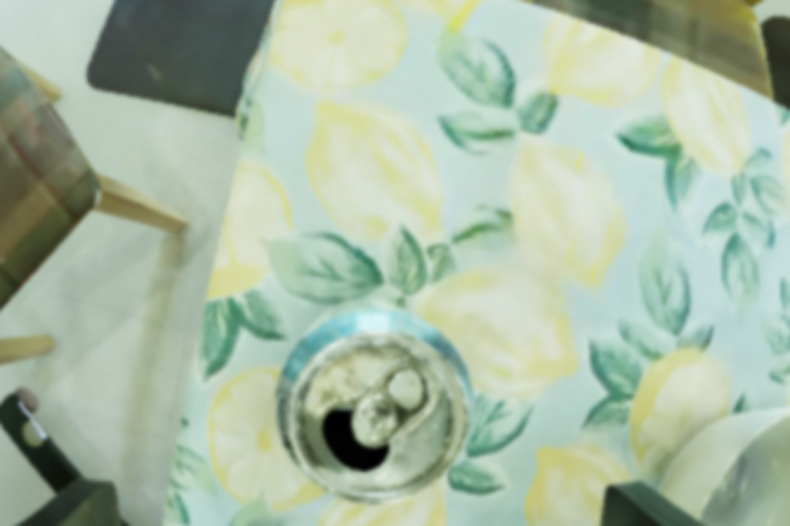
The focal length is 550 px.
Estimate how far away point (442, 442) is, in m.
0.163
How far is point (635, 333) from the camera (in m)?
0.282
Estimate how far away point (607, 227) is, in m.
0.282
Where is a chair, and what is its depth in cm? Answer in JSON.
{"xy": [692, 17], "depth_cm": 55.2}
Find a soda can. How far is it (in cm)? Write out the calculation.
Position in the image: (387, 416)
Opposite edges: (285, 360), (462, 448)
Apparent span = √((462 - 285)² + (448 - 360)²) = 198 px
Real span ≈ 6.1 cm
Distance = focal length · real span / apparent span = 550 · 6.1 / 198 = 16.9 cm
